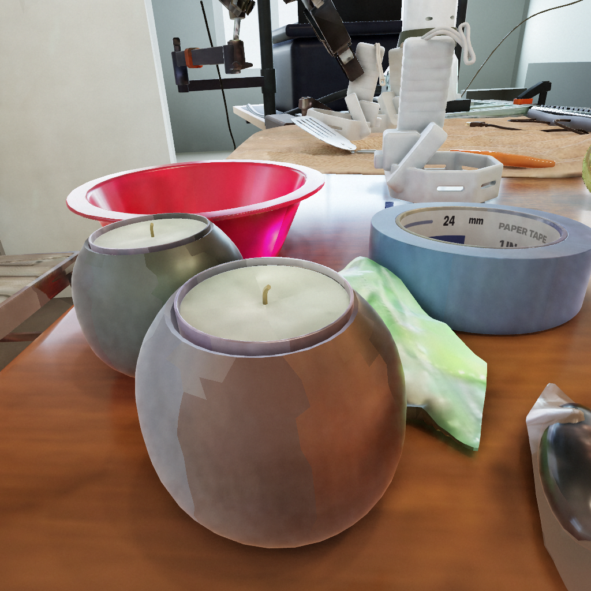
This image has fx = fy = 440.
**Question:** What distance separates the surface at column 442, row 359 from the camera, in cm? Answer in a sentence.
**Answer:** The distance between the lens and the surface at column 442, row 359 is 16.2 cm.

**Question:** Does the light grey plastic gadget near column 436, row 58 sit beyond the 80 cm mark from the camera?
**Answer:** nope

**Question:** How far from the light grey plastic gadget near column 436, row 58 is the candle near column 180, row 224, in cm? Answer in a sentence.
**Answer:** The straight-line distance between the candle near column 180, row 224 and the light grey plastic gadget near column 436, row 58 is 27.6 cm.

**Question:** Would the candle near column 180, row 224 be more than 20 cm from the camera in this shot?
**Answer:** nope

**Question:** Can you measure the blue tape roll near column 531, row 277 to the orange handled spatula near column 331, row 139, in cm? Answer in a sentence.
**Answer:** The blue tape roll near column 531, row 277 and the orange handled spatula near column 331, row 139 are 41.9 cm apart.

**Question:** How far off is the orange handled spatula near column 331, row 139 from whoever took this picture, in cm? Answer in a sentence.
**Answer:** The orange handled spatula near column 331, row 139 sits 54.9 cm from the camera.

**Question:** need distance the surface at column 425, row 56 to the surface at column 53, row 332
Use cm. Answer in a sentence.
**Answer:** Measured in 3D, the distance from the surface at column 425, row 56 to the surface at column 53, row 332 is 32.4 cm.

